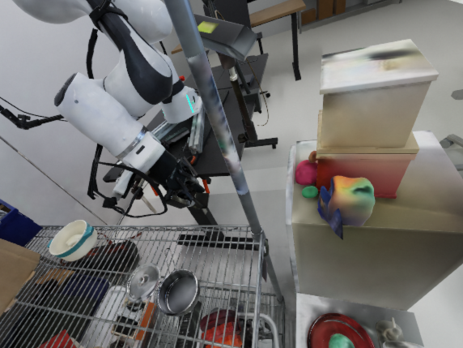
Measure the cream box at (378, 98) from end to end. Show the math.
Actual size ~ 16.2 cm
Endpoints: (378, 44), (378, 153)
Apparent size = 153 - 44 = 109 px
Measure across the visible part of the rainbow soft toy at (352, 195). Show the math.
Actual size ~ 9.3 cm
Endpoints: (325, 220), (369, 181)
Apparent size = sqrt((369 - 325)**2 + (220 - 181)**2) = 59 px
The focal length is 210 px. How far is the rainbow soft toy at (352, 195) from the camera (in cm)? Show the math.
Depth = focal length * actual size / apparent size = 210 * 9.3 / 59 = 33.1 cm
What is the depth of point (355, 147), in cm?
31.9
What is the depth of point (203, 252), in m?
1.39
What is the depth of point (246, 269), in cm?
122.3
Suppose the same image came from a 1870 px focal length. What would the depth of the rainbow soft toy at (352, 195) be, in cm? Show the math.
Depth = focal length * actual size / apparent size = 1870 * 9.3 / 59 = 294.8 cm
